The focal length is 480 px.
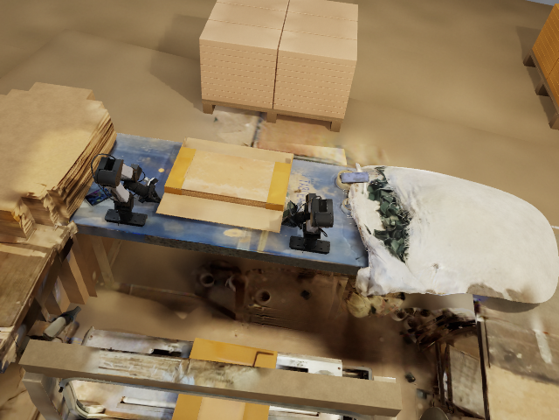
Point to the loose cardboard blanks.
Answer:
(44, 234)

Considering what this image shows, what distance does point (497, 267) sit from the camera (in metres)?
2.18

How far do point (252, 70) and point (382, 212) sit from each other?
1.85 metres

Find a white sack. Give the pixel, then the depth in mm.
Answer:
(430, 247), 2200 mm

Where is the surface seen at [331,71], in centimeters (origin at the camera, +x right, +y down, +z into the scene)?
(40.3, -107.3, 374.1)

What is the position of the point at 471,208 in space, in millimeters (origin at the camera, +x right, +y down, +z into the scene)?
(932, -6, 2346)

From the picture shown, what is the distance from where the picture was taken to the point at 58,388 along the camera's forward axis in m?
1.53

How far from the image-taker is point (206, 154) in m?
2.66

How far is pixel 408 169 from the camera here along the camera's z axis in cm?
270.3

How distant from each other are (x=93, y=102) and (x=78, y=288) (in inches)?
40.41

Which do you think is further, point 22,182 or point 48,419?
point 22,182

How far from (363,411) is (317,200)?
2.964 ft

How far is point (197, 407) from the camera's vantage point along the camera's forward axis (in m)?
1.66

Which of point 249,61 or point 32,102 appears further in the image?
point 249,61

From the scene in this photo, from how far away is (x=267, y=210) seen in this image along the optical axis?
248.2 cm

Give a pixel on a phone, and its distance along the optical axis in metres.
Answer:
(349, 178), 2.646 metres

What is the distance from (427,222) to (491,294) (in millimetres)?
423

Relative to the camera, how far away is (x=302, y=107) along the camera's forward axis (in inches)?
158.11

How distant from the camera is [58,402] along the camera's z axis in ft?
5.09

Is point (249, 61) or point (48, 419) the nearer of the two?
point (48, 419)
